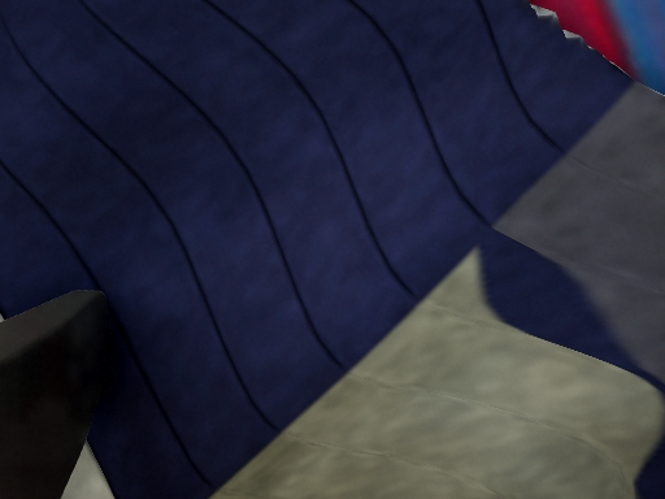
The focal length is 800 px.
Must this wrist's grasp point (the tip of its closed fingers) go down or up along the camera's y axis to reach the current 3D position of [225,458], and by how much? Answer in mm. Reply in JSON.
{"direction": "down", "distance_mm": 18}

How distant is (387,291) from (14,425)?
0.158ft

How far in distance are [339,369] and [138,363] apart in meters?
0.03

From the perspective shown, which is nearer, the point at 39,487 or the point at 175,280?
the point at 39,487

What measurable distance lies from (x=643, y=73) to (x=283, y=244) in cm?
5.7

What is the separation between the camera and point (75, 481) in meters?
0.12

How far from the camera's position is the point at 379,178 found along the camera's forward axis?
109mm

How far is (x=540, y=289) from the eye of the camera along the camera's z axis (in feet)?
0.36

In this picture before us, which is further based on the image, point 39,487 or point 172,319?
point 172,319

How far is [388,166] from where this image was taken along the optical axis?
0.11 metres

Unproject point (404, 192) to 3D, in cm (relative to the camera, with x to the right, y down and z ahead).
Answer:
(1.0, -0.8, 10.8)

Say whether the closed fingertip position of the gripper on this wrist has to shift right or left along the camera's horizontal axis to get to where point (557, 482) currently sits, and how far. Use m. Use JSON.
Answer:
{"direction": "right", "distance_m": 0.020}

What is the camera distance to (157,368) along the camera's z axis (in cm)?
11.4

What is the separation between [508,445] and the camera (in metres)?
0.11

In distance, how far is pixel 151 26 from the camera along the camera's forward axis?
106 mm

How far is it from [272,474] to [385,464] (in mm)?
17

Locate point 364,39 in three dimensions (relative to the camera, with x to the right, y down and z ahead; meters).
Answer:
(0.004, -0.029, 0.109)

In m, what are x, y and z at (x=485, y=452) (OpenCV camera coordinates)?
(0.021, 0.028, 0.111)

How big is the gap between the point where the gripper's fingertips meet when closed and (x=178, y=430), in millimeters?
37

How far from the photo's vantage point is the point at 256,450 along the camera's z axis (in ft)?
0.37

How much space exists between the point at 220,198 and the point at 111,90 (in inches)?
0.83

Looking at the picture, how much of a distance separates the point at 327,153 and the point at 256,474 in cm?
4.8

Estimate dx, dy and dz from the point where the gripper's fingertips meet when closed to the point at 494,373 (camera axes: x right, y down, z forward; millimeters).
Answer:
(11, 6, 0)

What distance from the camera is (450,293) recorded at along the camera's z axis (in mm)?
108
